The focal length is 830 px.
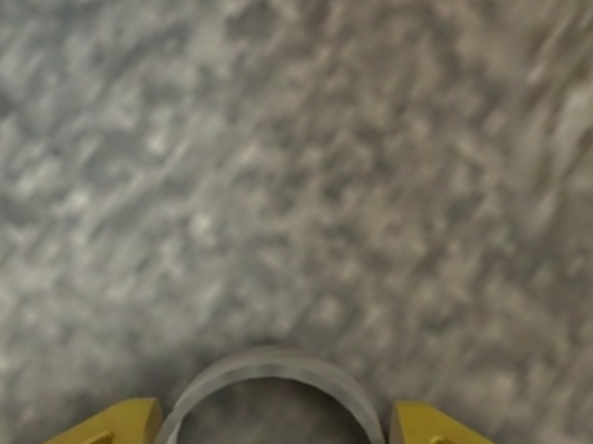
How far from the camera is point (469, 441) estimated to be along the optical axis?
0.356 ft

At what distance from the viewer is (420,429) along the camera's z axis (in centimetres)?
11.1

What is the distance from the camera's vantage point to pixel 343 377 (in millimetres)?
119

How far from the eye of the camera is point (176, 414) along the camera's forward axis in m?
0.111
